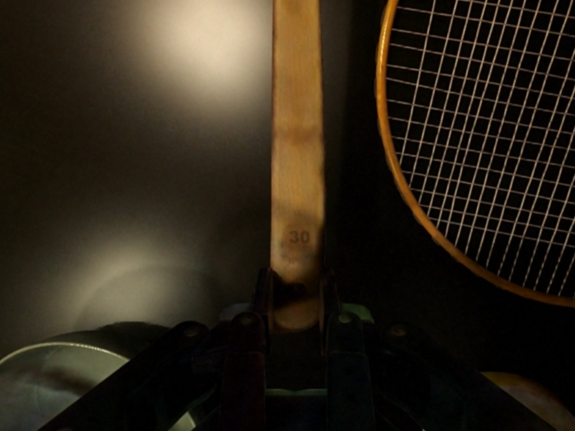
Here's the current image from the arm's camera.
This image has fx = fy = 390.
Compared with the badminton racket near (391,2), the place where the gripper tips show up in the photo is lower.
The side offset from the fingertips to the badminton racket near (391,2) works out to 5.3 centimeters right.
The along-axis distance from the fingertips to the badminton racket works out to 9.9 centimeters.
